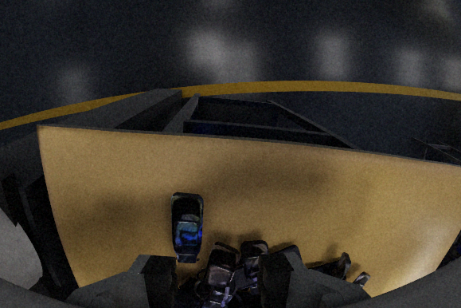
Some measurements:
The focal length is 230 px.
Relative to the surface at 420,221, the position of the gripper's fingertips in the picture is lower.
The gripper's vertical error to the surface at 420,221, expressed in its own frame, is 0.029 m down.
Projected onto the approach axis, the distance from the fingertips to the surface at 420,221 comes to 0.085 m.
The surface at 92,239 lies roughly 0.137 m from the fingertips.
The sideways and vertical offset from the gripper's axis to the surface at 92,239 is 0.107 m to the left and 0.030 m down.
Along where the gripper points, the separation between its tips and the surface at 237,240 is 0.080 m.
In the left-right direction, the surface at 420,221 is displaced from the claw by 0.226 m to the right.
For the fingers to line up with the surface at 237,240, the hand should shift 0.016 m to the right.
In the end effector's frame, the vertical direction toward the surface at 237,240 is down.
